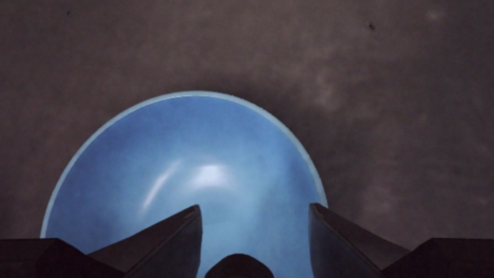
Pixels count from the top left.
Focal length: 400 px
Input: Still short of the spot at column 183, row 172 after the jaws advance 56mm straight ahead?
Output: yes
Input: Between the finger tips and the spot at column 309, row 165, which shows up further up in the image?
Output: In the image, the spot at column 309, row 165 appears further up.
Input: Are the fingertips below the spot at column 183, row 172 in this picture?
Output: Yes.
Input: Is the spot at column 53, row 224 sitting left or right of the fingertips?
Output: From what I can see, left.
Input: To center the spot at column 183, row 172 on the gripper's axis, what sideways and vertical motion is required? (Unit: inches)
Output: The gripper should go 1.7in to the left and 0.8in down.
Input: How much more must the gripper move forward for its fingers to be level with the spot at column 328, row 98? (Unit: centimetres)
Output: 12.3cm or so.
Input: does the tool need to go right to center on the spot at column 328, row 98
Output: yes
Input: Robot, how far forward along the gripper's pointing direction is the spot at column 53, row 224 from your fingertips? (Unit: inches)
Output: Approximately 2.2in.
